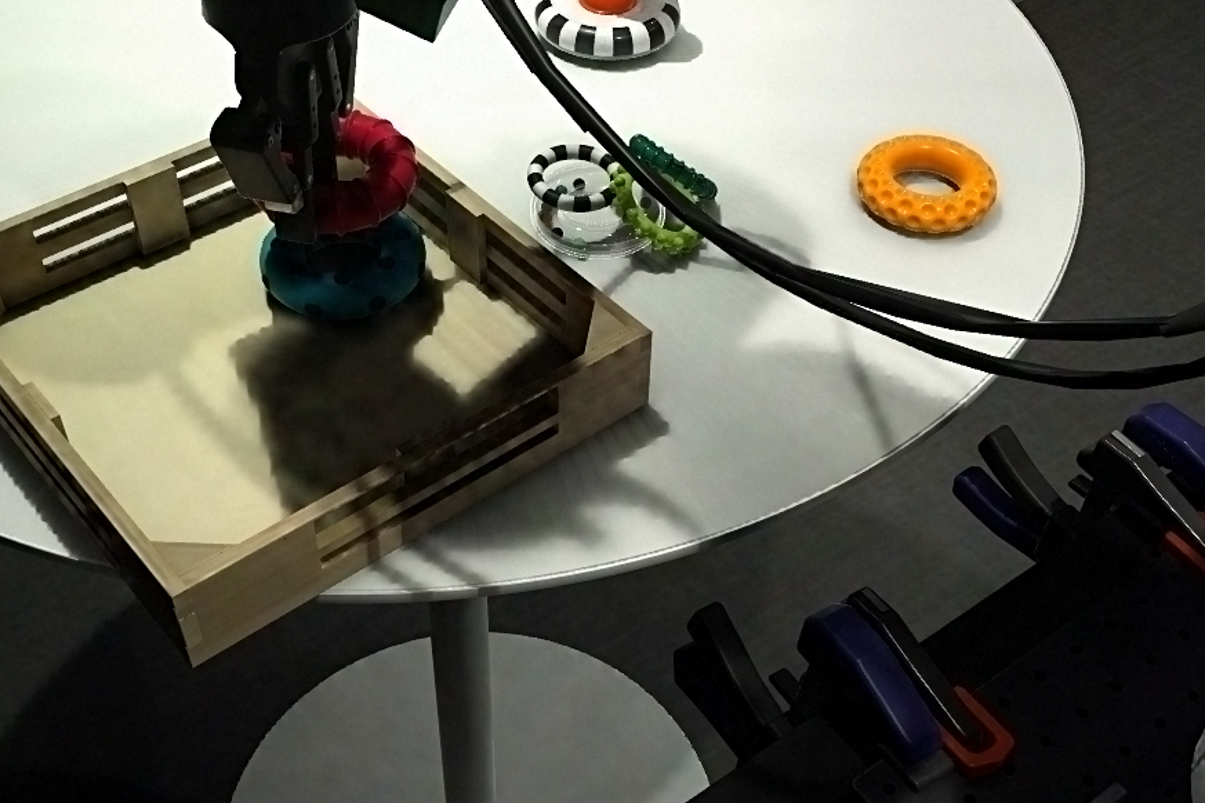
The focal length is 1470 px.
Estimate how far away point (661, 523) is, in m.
0.749
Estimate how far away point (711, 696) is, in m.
0.794
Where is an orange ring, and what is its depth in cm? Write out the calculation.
Location: (881, 184)
Endpoints: (857, 183), (996, 183)
Apparent size = 996 − 857 = 139 px
Physical size ≈ 8.7 cm
Depth = focal length × physical size ÷ apparent size = 1470 × 8.7 ÷ 139 = 92.0 cm
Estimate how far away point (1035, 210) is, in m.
0.938
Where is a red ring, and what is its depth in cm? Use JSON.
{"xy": [363, 138], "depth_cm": 82.3}
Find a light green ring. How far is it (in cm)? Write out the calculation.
Location: (638, 217)
Endpoints: (609, 184), (688, 252)
Apparent size = √((688 − 609)² + (252 − 184)²) = 104 px
Physical size ≈ 6.3 cm
Depth = focal length × physical size ÷ apparent size = 1470 × 6.3 ÷ 104 = 89.0 cm
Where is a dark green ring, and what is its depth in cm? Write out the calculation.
Location: (643, 146)
Endpoints: (630, 138), (714, 196)
Apparent size = √((714 − 630)² + (196 − 138)²) = 102 px
Physical size ≈ 6.3 cm
Depth = focal length × physical size ÷ apparent size = 1470 × 6.3 ÷ 102 = 90.8 cm
